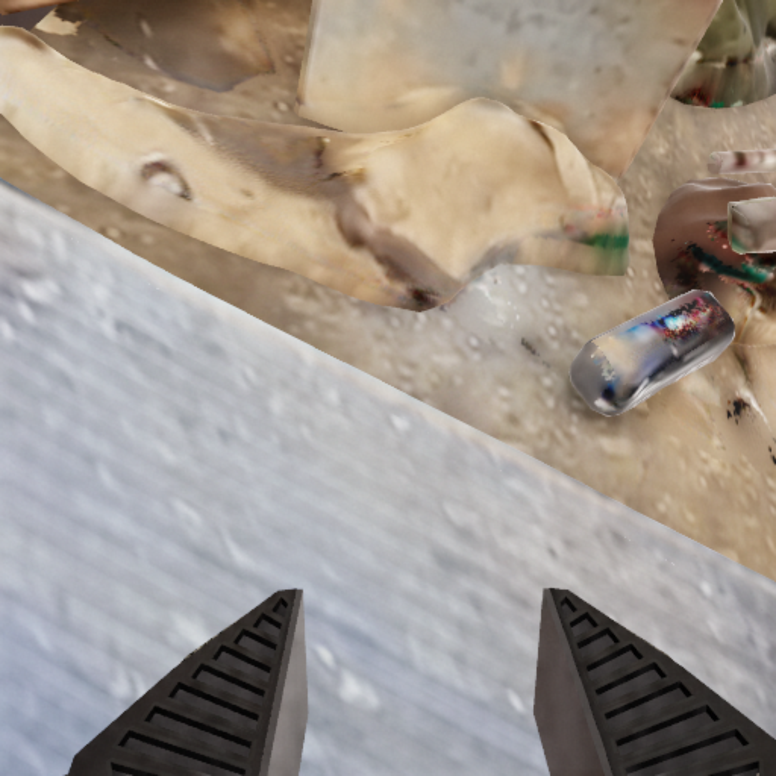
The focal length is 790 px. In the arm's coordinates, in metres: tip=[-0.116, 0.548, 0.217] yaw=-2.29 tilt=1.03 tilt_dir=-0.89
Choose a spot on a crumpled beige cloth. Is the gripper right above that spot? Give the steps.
Crumpled beige cloth: at (258, 188)
Where the gripper would land: below the picture
Error right in the picture ≈ -0.039 m
Error up in the picture ≈ 0.284 m
Picture right, in the arm's axes = (cos(yaw), sin(yaw)) = (cos(-2.29), sin(-2.29)) = (-0.659, -0.752)
Picture up, in the arm's axes = (-sin(yaw), cos(yaw)) = (0.752, -0.659)
Move = error right · picture right + error up · picture up = -0.039 · (-0.659, -0.752) + 0.284 · (0.752, -0.659) = (0.239, -0.158) m
Target = tip + move = (-0.116, 0.548) + (0.239, -0.158) = (0.123, 0.390) m
Distance to move = √(0.239² + (-0.158)²) = 0.287 m
Lined up (within 0.02 m)? 0.287 ≥ 0.02, so no
